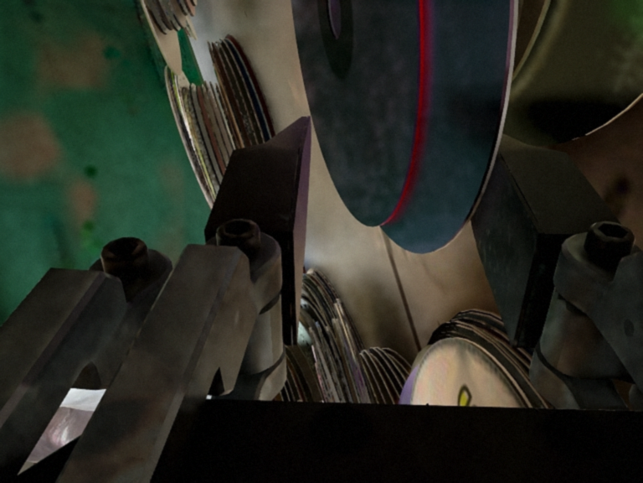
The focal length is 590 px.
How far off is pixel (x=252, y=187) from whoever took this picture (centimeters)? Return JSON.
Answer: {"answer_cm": 8.9}
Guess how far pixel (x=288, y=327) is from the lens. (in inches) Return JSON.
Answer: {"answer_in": 3.5}
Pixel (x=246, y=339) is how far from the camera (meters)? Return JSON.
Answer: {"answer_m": 0.066}
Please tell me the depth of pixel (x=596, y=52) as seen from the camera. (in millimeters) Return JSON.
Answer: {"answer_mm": 96}
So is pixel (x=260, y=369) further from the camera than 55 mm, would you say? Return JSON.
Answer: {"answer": true}
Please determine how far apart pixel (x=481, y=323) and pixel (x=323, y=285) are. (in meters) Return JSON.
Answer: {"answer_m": 0.217}
